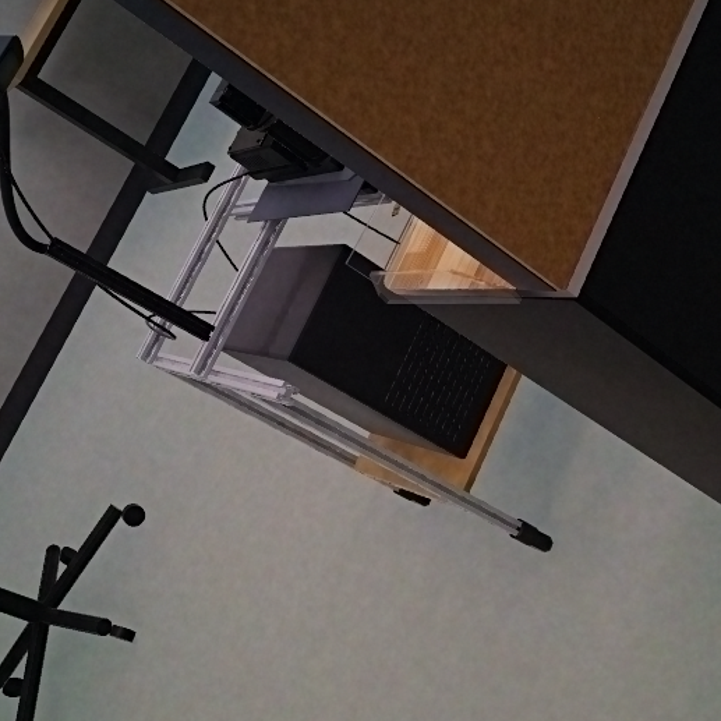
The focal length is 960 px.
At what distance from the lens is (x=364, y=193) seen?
1.032m

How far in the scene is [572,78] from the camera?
660mm

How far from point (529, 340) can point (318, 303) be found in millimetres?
375

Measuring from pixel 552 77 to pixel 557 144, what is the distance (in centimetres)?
4.5

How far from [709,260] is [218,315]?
0.604 meters

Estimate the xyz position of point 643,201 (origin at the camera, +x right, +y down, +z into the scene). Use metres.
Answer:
(0.209, -0.117, 0.702)

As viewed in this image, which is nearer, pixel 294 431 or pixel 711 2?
pixel 711 2

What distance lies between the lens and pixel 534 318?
0.761 m

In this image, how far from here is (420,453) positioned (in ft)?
4.477

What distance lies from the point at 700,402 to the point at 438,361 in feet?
1.642

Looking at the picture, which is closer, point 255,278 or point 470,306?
point 470,306

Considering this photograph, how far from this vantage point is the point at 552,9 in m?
0.646

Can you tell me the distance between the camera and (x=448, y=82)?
0.610m

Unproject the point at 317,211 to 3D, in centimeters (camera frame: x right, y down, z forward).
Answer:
(-4.6, -15.8, 101.9)

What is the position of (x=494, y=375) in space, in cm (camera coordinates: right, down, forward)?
(18.0, 2.1, 128.5)

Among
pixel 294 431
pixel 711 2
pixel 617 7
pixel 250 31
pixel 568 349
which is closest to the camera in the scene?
pixel 250 31

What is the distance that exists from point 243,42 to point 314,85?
0.049 m

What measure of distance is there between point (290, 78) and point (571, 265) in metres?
0.242

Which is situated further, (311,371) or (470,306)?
(311,371)

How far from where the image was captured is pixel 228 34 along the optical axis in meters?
0.537

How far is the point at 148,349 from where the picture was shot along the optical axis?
1315 mm

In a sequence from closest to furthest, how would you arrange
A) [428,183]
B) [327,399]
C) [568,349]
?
[428,183], [568,349], [327,399]

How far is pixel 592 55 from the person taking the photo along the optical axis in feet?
2.187
